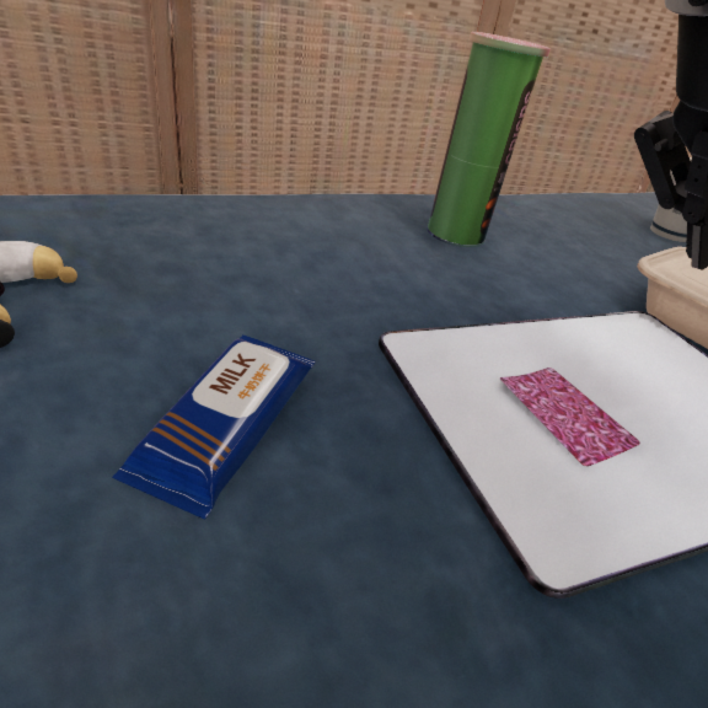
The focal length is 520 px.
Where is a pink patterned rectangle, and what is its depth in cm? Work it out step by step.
Position in the image: (572, 429)
Edge pixels: (518, 375), (614, 455)
Span in the image = sqrt((614 - 518)^2 + (455 - 375)^2) = 125 px
True span ≈ 8.6 cm
Depth = focal length * true span / span in the image = 520 * 8.6 / 125 = 35.8 cm
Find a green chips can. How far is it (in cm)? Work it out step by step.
Position in the image: (479, 176)
Edge pixels: (448, 138), (512, 154)
Span in the image = sqrt((512 - 448)^2 + (154 - 138)^2) = 66 px
True span ≈ 6.9 cm
Depth = focal length * true span / span in the image = 520 * 6.9 / 66 = 54.4 cm
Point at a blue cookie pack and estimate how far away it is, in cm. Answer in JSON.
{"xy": [186, 454], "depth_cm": 26.7}
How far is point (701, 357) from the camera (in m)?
0.47
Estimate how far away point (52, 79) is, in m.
0.76
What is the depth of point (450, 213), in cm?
57.7
